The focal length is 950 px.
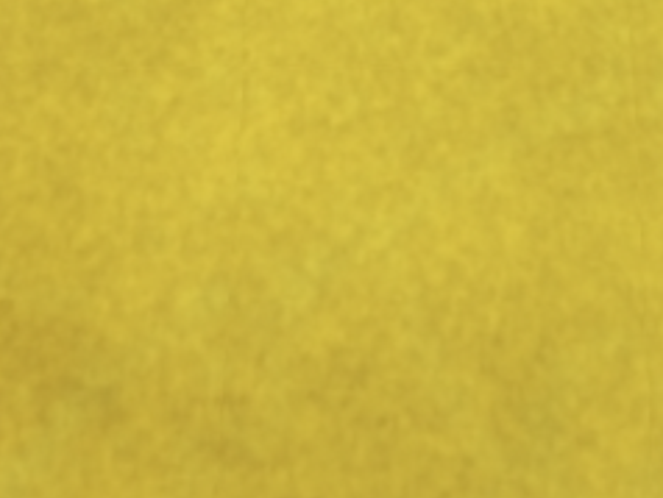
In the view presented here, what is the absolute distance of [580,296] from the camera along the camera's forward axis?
163mm

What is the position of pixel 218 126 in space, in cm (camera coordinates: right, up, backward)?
(-2.0, 2.3, -17.5)

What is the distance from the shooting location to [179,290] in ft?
0.562

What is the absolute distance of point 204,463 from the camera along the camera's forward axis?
6.55 inches

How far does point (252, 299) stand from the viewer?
6.68 inches

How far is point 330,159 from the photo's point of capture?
0.172 metres

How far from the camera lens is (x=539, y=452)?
160 mm

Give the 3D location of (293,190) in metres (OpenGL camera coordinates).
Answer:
(-0.006, 0.011, -0.172)

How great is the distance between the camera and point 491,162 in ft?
0.552

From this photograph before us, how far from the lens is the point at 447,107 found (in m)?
0.171

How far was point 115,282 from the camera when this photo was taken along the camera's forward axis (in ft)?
0.567
